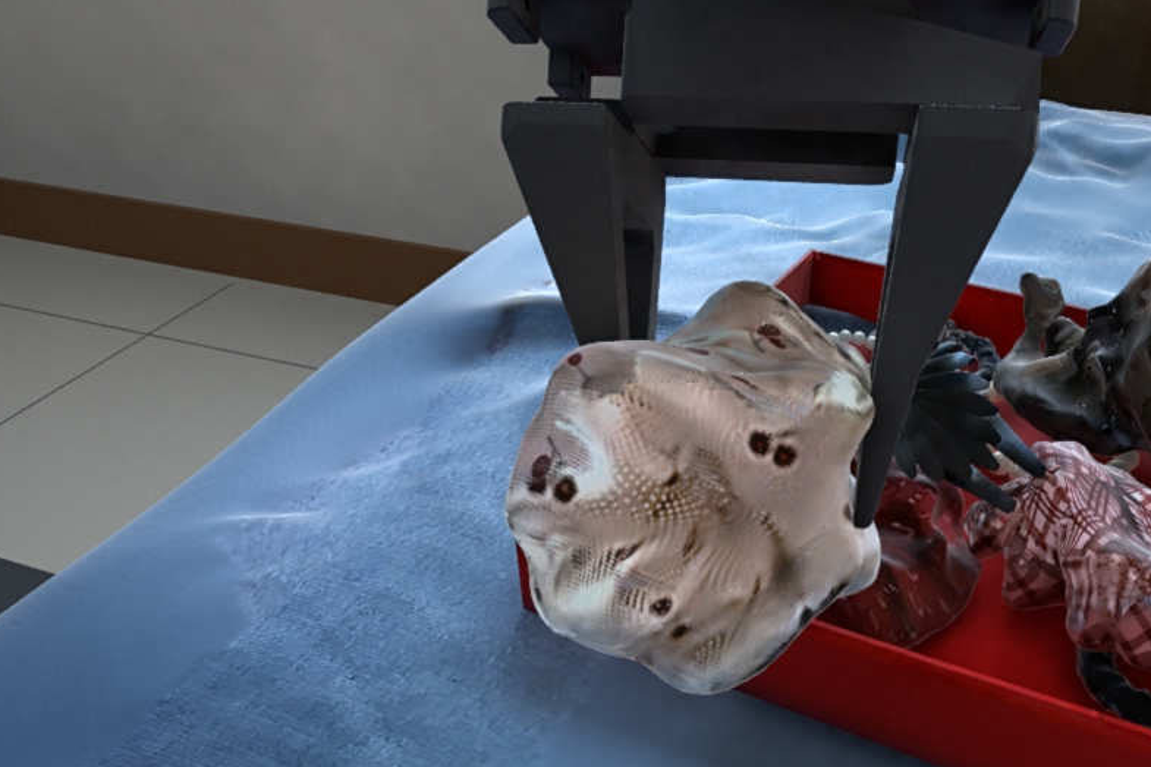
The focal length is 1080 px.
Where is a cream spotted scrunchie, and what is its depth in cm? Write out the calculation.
Location: (672, 527)
Opposite edges: (529, 571), (869, 426)
Size in pixels = sqrt((869 - 529)^2 + (571 - 426)^2) = 370 px
Real size: about 6.6 cm
Depth = focal length * real size / size in pixels = 1080 * 6.6 / 370 = 19.3 cm
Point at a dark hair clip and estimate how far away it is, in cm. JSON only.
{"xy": [959, 423], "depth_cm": 32.9}
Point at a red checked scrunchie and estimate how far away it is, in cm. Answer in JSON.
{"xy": [1135, 578], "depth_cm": 29.7}
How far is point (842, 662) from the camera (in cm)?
30.1
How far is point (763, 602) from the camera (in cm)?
20.5
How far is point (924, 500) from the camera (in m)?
0.344
